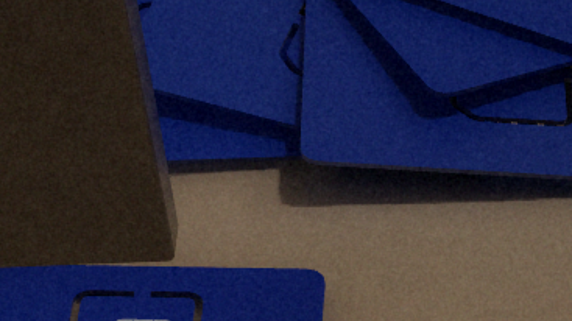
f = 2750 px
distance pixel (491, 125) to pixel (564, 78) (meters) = 0.016
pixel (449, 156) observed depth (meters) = 0.388
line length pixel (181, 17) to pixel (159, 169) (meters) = 0.108
